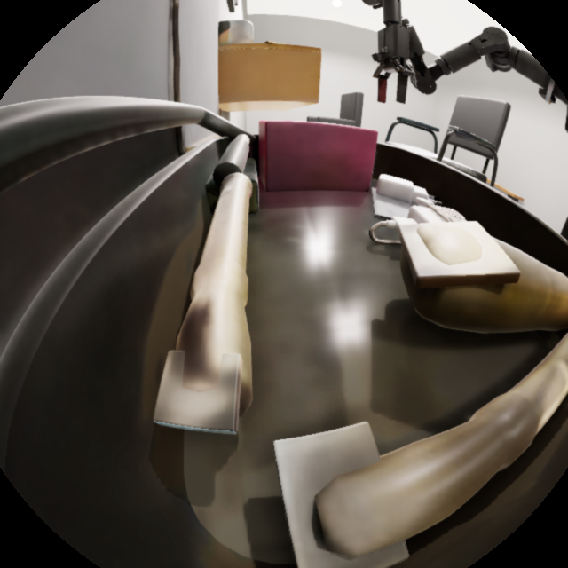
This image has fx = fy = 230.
Camera-wise, the small white block seen at (398, 189) or the beige-brown stick seen at (335, 513), which is closer? The beige-brown stick, by the look of it.
I want to know how far the long beige stick seen at (199, 390) is from the pink box seen at (288, 161). Use meters. They're about 0.218 metres apart.
depth from camera for the brown tapered handle seen at (503, 286)
Use meters. About 0.059 metres.
Estimate the camera's range to the surface at (259, 374). Use meters. I'd say 0.078 metres.
Which one is deeper in the image, the long beige stick seen at (199, 390) or the cord seen at (176, 81)? The cord is deeper.
